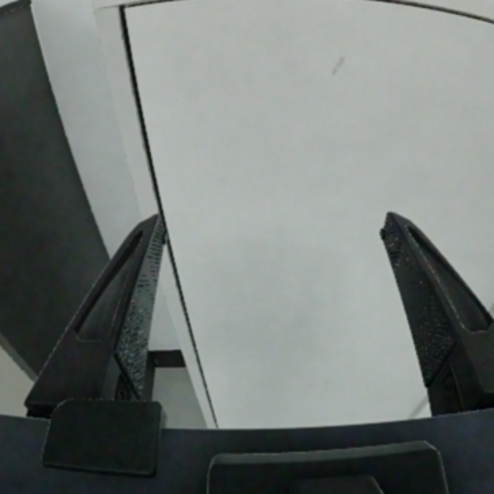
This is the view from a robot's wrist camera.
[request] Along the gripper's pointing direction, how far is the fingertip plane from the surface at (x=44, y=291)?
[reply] Approx. 215 millimetres
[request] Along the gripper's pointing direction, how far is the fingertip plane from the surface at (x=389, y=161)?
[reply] Approx. 103 millimetres
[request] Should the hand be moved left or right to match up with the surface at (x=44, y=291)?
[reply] Left
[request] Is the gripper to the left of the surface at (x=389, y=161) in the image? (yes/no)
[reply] Yes
